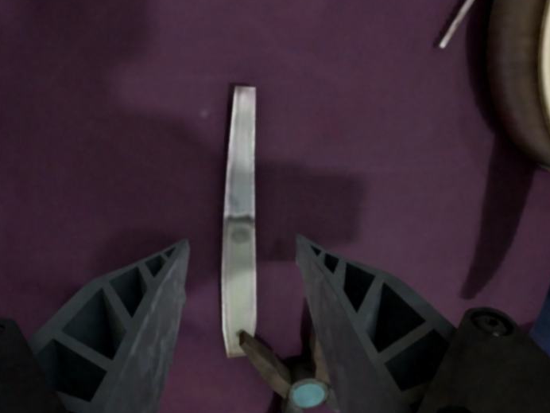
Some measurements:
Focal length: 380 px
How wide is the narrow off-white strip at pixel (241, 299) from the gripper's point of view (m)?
About 0.011 meters.

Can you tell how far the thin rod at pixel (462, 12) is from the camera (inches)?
About 4.2 inches.

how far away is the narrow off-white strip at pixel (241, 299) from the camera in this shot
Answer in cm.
About 14.2 centimeters.

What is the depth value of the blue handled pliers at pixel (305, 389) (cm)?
About 14.9 centimeters.

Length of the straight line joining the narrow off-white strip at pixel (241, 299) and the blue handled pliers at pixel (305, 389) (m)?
About 0.046 meters.

